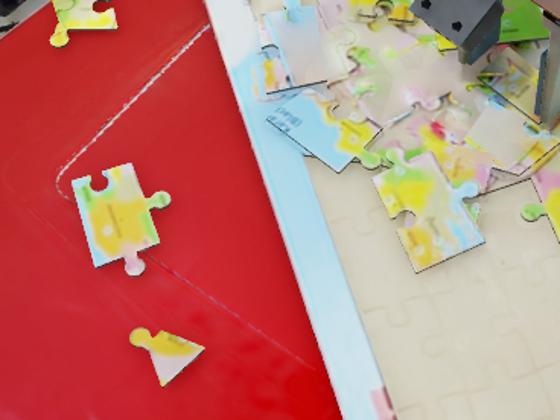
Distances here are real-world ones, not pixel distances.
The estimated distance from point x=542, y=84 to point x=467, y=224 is 68 mm.
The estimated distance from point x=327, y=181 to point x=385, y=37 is 83 mm.
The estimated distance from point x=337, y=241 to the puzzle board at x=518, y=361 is 95 mm.
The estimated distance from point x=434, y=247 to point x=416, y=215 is 17 mm.
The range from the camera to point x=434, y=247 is 615 mm.
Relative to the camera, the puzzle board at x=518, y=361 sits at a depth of 589 mm.
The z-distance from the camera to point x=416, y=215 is 624 mm.
